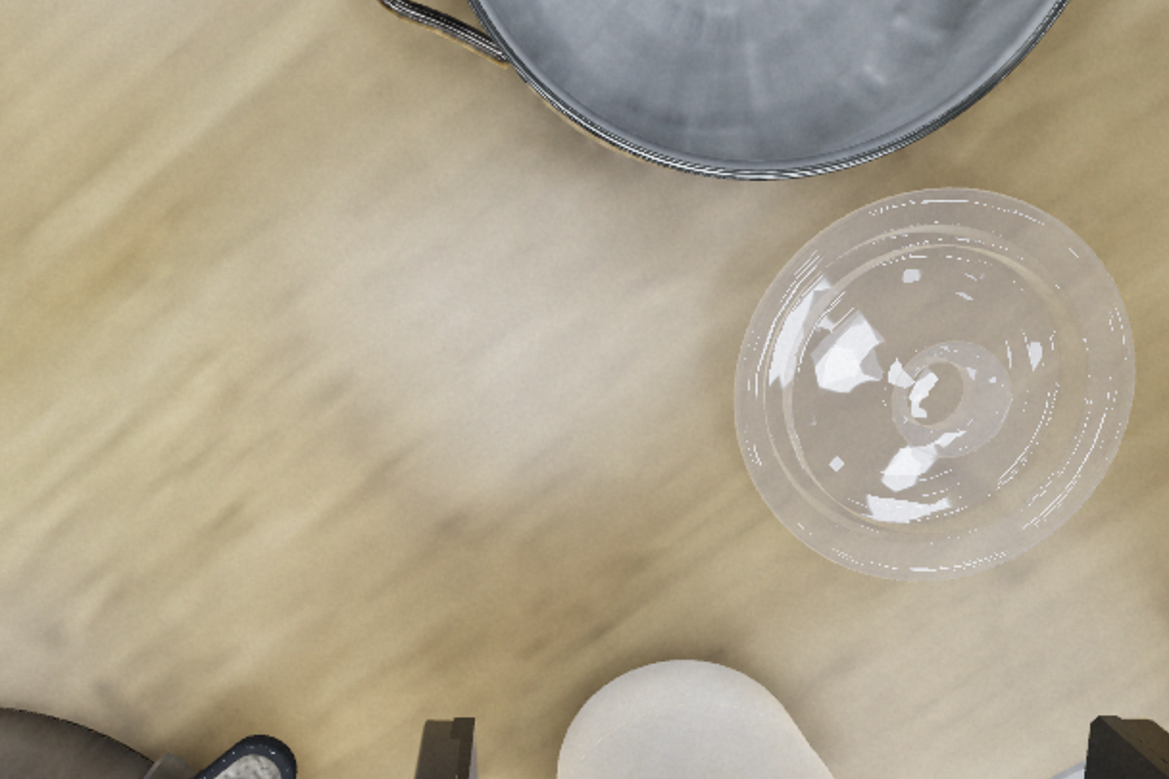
[request] How far back from the lens is the clear lid seen at (1004,345)?
[a] 10.0 in
[b] 6.8 in
[c] 4.6 in
[d] 14.7 in
[reply] a
[request] the clear lid seen at (1004,345) how wide
[a] 3.5 in
[b] 0.7 in
[c] 1.6 in
[reply] a
